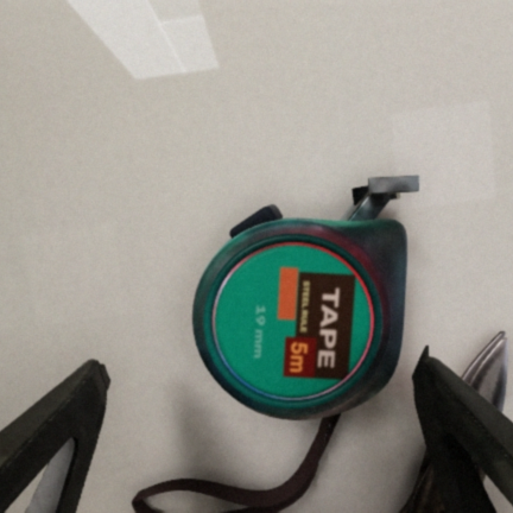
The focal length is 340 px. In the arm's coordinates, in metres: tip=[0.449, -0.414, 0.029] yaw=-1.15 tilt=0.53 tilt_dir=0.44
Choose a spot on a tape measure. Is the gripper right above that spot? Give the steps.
Tape measure: pixel (278, 298)
Where the gripper would land: (263, 330)
Gap right in the image ≈ 0.005 m
Gap up in the image ≈ 0.023 m
Image right, in the arm's axes = (cos(yaw), sin(yaw)) = (cos(-1.15), sin(-1.15)) = (0.408, -0.913)
Image up, in the arm's axes = (-sin(yaw), cos(yaw)) = (0.913, 0.408)
Move = gap right × image right + gap up × image up = 0.005 × (0.408, -0.913) + 0.023 × (0.913, 0.408) = (0.023, 0.005) m
Target = tip + move = (0.449, -0.414) + (0.023, 0.005) = (0.472, -0.409) m
Length of the move = √(0.023² + 0.005²) = 0.024 m
Lined up (within 0.02 m)? 0.024 ≥ 0.02, so no
